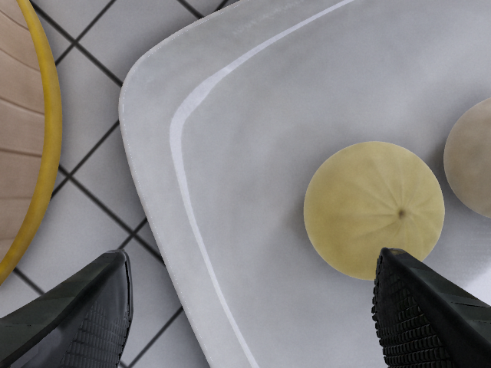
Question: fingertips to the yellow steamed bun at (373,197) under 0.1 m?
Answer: yes

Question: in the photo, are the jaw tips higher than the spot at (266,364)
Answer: yes

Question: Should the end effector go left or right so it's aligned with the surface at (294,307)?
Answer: right

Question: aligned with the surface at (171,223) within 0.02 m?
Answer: no

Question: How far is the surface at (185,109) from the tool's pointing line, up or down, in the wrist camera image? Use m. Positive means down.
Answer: -0.031

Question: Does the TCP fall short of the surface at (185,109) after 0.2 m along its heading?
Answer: no

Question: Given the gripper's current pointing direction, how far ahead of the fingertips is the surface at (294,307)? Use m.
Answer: 0.052

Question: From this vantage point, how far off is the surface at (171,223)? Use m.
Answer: 0.175

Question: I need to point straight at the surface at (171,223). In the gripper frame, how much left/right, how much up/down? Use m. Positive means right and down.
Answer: -0.033, 0.013

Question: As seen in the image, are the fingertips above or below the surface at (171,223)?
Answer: below

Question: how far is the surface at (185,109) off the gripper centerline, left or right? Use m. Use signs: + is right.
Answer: -0.027

